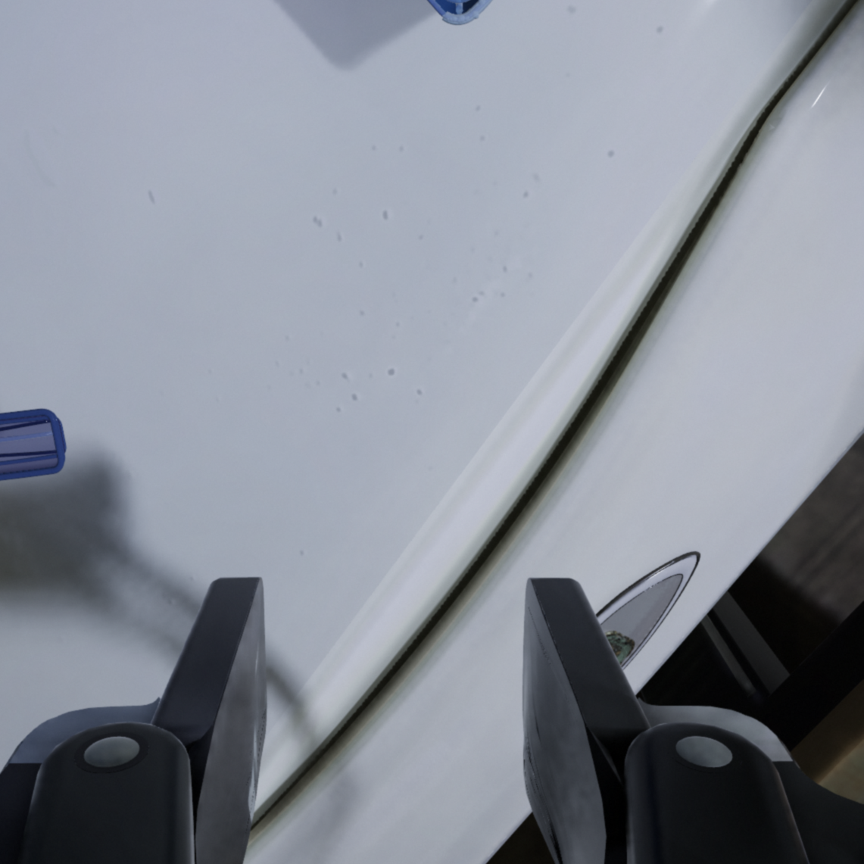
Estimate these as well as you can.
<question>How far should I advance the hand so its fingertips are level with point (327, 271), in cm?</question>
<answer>~16.3 cm.</answer>
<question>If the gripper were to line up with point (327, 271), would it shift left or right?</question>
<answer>Left.</answer>
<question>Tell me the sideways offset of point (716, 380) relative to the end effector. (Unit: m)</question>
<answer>Right: 0.103 m.</answer>
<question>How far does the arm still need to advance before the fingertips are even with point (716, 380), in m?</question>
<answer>~0.187 m.</answer>
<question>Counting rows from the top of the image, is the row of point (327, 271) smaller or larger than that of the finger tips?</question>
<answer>Smaller.</answer>
